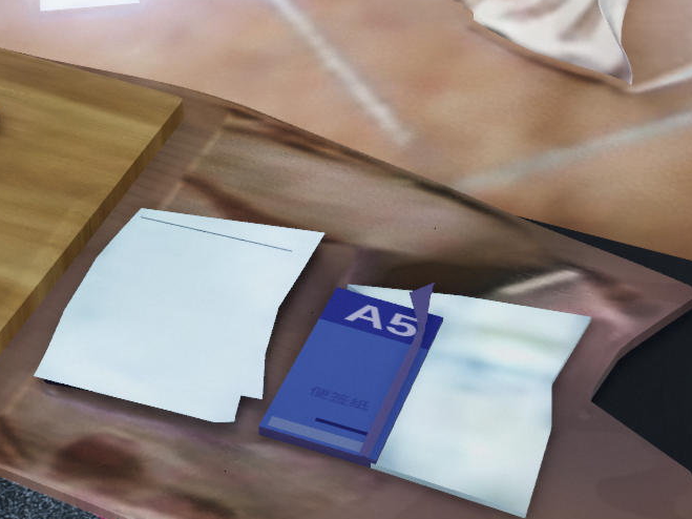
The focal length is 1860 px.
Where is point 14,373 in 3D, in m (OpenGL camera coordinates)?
(-0.189, -0.065, -1.058)

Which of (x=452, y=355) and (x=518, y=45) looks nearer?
(x=452, y=355)

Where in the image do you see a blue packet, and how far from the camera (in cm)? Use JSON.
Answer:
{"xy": [356, 358], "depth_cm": 106.7}

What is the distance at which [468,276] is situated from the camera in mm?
1135

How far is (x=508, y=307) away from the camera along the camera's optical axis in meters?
1.109

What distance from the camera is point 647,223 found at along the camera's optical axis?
190.9cm

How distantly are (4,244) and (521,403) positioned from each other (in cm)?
32.4

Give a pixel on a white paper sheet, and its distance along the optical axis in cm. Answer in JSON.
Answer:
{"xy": [208, 329], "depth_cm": 107.6}

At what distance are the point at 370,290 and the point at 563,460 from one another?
16.7cm

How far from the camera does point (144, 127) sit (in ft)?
3.970

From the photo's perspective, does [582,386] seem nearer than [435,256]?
Yes

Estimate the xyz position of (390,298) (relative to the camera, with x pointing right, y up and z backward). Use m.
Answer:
(0.026, -0.023, -1.110)

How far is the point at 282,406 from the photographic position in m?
1.036

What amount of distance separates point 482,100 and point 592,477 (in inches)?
42.78

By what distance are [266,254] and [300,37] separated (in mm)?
1045

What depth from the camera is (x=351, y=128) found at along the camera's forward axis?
2.013 metres

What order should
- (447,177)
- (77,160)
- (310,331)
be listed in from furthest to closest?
(447,177), (77,160), (310,331)

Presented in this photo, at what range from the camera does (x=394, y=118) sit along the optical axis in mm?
2030

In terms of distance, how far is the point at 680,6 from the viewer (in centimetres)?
221.6
